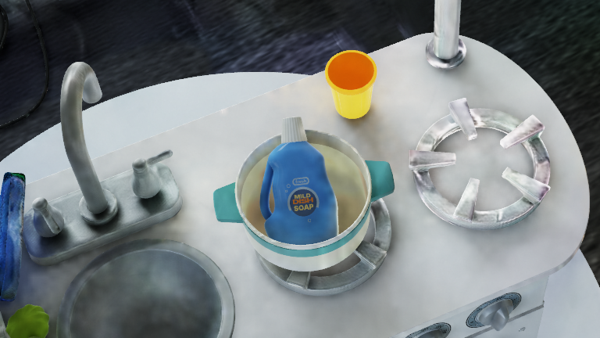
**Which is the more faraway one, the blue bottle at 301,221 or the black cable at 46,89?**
The black cable.

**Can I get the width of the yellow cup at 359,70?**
Approximately 0.05m.

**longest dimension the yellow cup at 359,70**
Approximately 0.07m.

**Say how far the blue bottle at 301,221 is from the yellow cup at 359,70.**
Approximately 0.20m.

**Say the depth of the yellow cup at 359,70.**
Approximately 1.23m.

